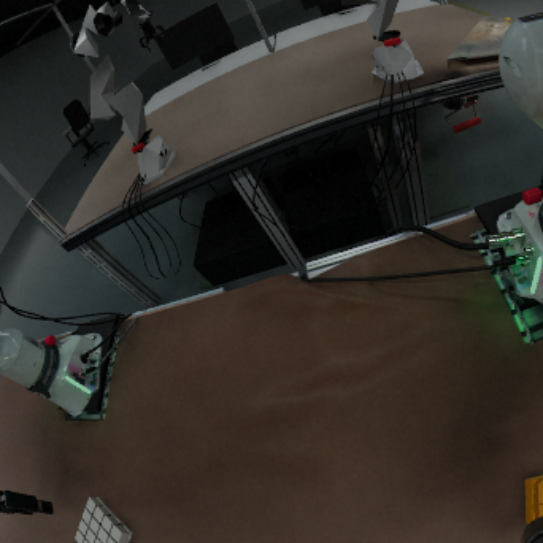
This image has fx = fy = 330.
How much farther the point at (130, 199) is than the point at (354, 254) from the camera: 66 centimetres.
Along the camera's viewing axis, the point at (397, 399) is 42 centimetres out.
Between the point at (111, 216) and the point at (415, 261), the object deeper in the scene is the point at (111, 216).
